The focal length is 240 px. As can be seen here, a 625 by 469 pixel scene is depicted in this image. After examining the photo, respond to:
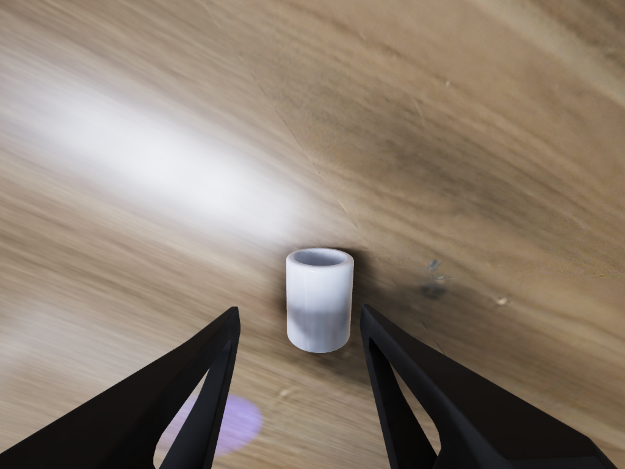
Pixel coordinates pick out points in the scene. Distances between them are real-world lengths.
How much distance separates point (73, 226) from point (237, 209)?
0.088 meters

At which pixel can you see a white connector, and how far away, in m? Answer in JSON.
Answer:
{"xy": [308, 287], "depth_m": 0.104}

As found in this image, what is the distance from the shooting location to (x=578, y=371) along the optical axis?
15.9 centimetres

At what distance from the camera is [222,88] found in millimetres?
114

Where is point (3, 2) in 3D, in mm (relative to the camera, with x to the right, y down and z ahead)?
(-136, -102, 104)

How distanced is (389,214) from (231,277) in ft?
0.315

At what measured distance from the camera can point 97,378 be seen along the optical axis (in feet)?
0.487

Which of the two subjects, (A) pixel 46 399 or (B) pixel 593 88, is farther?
(A) pixel 46 399

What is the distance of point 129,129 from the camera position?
11.7cm

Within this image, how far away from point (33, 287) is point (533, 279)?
291mm

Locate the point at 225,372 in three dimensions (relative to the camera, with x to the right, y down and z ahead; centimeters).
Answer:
(-3.4, 5.4, 9.2)

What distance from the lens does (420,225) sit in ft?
0.435

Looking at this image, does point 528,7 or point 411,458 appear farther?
point 528,7

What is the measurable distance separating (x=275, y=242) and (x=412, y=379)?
0.090 meters

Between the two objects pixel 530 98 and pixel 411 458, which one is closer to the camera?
pixel 411 458

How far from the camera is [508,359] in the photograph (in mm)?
155

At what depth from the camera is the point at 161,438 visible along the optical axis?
0.526 ft

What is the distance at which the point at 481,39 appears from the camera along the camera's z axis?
0.113m
